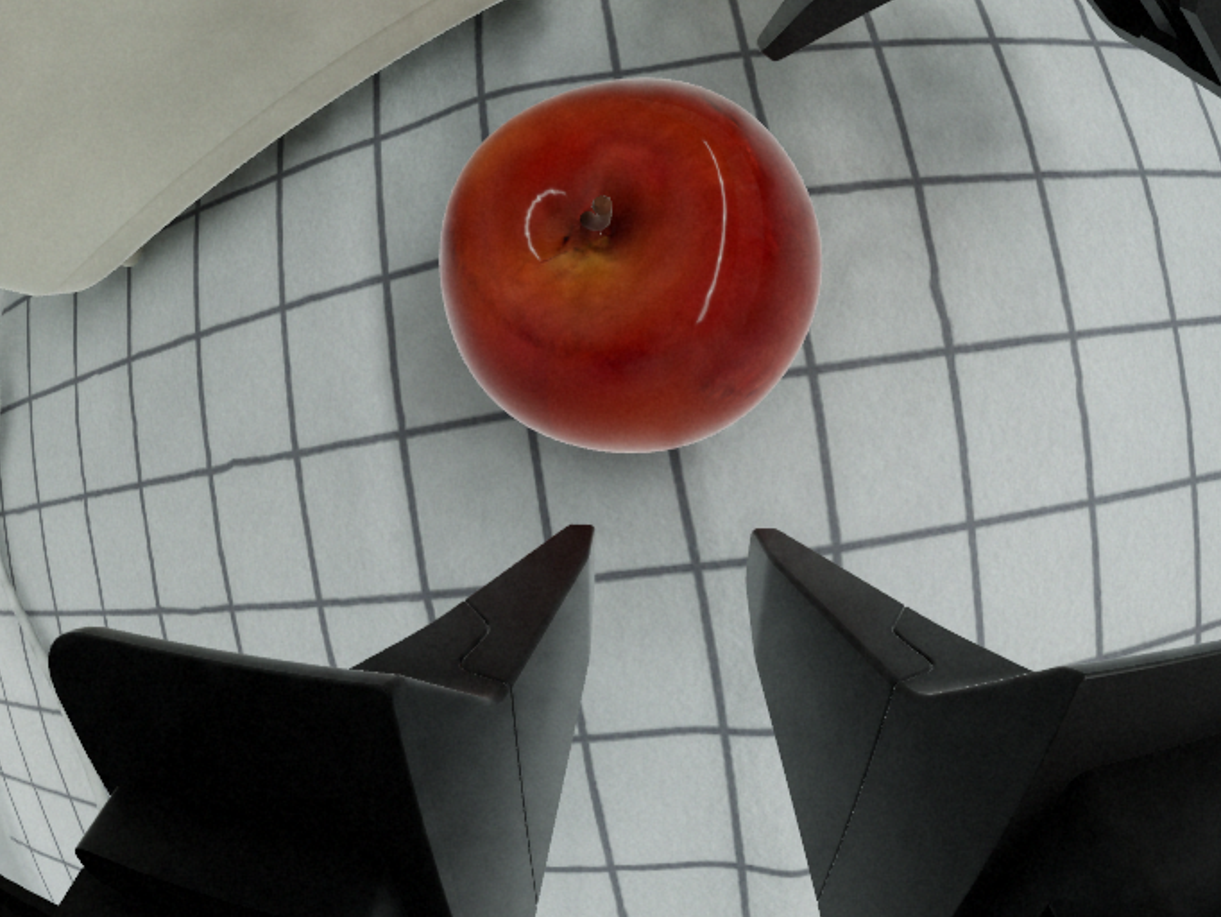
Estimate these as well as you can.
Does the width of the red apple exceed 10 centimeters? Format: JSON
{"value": false}
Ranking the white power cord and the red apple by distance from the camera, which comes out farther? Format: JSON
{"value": "white power cord"}
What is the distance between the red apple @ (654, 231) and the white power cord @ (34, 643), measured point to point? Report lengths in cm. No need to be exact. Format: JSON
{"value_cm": 32}
